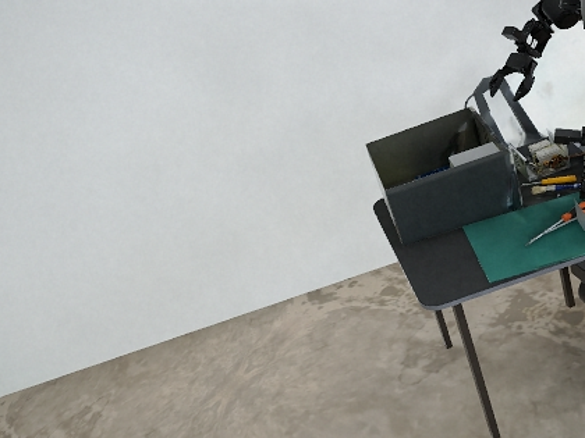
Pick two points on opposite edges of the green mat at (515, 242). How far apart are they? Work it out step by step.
Physical size ≈ 31.2 cm
Edge pixels: (476, 254), (580, 223)
Size in the image = sqrt((580 - 476)^2 + (254 - 223)^2) = 109 px
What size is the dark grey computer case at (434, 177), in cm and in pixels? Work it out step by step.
Physical size ≈ 40.9 cm
Edge pixels: (383, 194), (511, 152)
Size in the image = sqrt((511 - 383)^2 + (194 - 152)^2) = 135 px
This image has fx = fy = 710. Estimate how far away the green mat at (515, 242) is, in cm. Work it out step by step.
Depth = focal length * physical size / size in the image = 710 * 31.2 / 109 = 203.2 cm
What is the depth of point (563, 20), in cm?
226.7
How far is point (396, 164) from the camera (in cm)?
267.3
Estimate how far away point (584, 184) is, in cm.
214.4
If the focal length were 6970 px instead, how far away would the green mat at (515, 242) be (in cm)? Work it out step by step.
Depth = focal length * physical size / size in the image = 6970 * 31.2 / 109 = 1995.1 cm
